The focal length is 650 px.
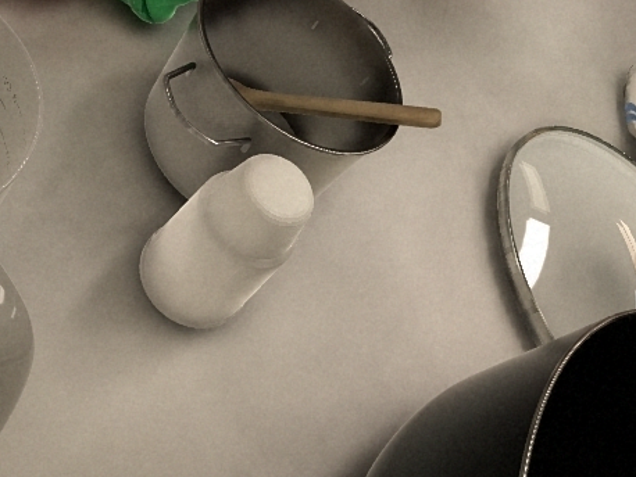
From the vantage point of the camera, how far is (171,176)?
0.895ft

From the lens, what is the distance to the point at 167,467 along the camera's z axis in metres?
0.23

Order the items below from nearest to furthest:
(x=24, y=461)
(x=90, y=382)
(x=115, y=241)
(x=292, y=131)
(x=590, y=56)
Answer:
1. (x=24, y=461)
2. (x=90, y=382)
3. (x=115, y=241)
4. (x=292, y=131)
5. (x=590, y=56)

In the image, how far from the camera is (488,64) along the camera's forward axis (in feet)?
1.59

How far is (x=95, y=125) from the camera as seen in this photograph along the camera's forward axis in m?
0.27

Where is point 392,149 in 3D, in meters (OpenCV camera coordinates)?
(0.043, -0.052, 0.375)

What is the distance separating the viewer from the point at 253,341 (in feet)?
0.88

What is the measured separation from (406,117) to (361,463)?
14.2 cm

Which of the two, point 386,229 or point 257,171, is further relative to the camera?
point 386,229

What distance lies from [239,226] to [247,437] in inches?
3.39

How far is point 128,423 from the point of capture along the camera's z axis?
0.742 ft

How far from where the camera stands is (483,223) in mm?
390

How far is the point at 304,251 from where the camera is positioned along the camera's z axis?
11.97 inches

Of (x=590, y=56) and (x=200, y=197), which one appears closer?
(x=200, y=197)

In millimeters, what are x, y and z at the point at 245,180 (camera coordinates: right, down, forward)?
(-23, -18, 208)

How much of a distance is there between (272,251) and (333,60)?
0.13m

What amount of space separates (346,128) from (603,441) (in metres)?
0.20
